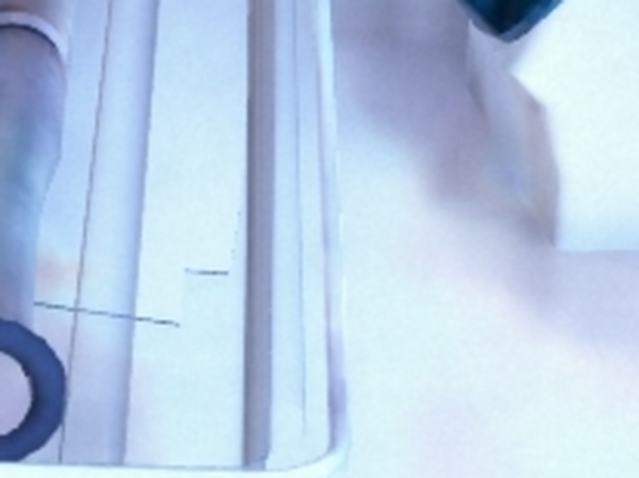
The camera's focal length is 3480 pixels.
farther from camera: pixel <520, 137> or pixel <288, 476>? That's pixel <520, 137>.
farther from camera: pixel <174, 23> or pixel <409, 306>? That's pixel <174, 23>.
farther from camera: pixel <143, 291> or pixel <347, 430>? That's pixel <143, 291>.
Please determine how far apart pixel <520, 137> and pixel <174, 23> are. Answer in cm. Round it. It comes to 5 cm.
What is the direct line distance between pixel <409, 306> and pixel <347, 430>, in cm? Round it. Close to 6 cm.
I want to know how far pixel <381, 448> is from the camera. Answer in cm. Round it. I'd estimate 26 cm.
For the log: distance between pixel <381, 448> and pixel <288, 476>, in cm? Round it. Looks like 4 cm.
